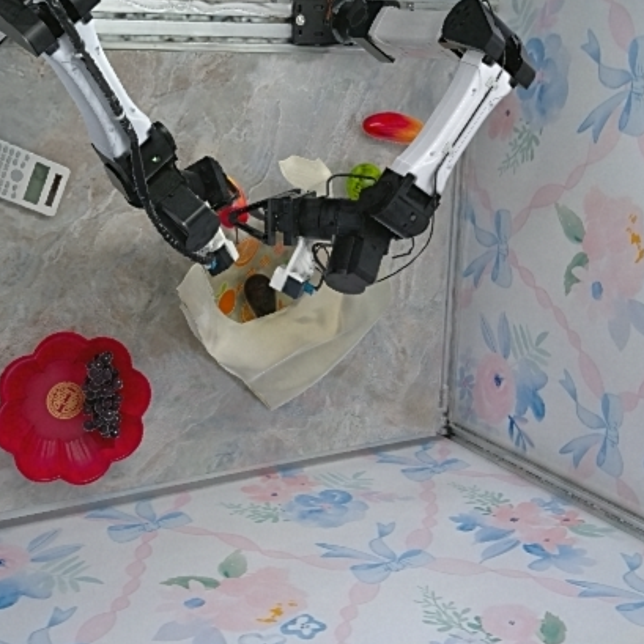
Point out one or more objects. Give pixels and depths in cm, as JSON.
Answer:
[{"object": "dark purple grapes", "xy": [101, 394], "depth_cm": 153.1}]

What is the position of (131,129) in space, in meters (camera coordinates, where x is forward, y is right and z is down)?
(1.158, -0.216, -0.216)

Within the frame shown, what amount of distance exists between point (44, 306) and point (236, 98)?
0.45 m

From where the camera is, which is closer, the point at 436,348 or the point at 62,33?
the point at 62,33

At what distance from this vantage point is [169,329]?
5.443 feet

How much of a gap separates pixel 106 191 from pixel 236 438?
49.3cm

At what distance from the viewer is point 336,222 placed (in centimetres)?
138.6

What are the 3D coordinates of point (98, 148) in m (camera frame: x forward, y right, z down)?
(1.202, -0.264, -0.202)

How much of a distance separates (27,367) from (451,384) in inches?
34.98

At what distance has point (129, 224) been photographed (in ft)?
5.21

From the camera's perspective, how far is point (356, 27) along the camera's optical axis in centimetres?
157.4

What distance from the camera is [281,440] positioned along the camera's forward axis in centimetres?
181.9

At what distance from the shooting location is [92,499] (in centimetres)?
165.6

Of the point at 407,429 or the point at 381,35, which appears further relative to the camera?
the point at 407,429

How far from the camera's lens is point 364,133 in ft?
5.79

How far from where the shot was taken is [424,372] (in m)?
1.95

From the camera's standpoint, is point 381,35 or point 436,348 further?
point 436,348

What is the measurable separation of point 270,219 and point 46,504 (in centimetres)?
62.6
